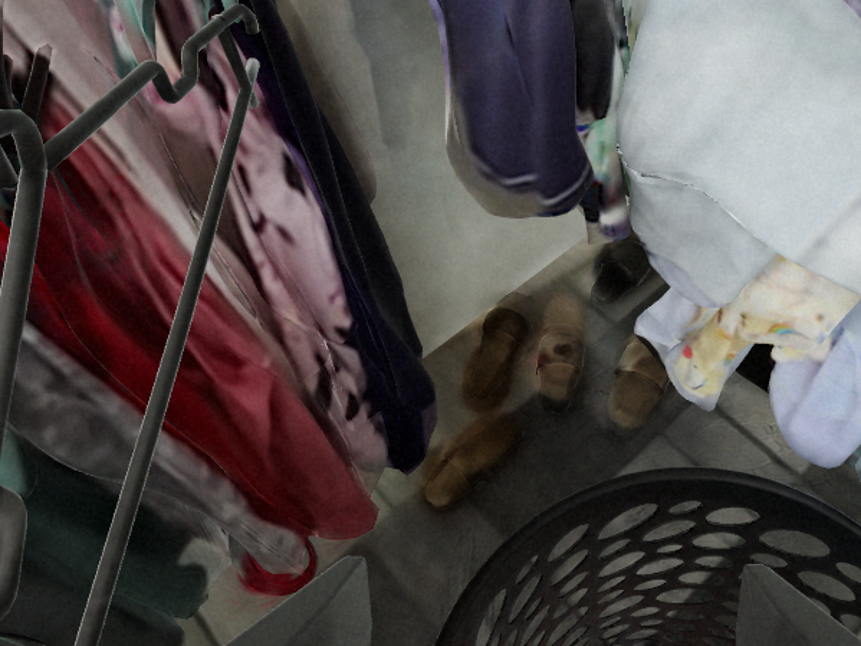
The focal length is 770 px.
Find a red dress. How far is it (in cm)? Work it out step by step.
Location: (216, 409)
Edges: (224, 473), (287, 386)
Size in the image = √((287 − 224)² + (473 − 386)²) = 107 px
True size ≈ 7.7 cm
Depth = focal length × true size ÷ size in the image = 770 × 7.7 ÷ 107 = 55.4 cm
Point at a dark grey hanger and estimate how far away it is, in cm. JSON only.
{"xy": [12, 297], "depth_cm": 15.6}
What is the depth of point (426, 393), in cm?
85.7
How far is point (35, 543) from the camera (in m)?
0.490
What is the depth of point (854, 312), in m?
0.569
